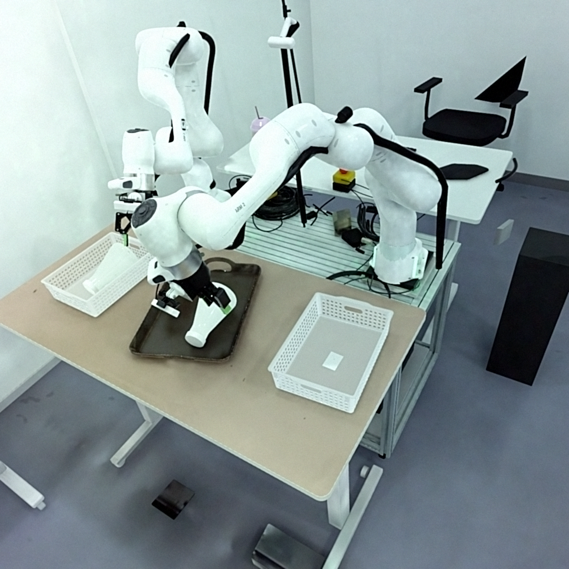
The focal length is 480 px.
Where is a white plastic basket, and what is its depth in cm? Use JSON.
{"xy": [335, 347], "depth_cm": 122.3}
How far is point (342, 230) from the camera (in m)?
1.842
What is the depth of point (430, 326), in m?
2.399
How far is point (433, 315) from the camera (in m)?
2.527
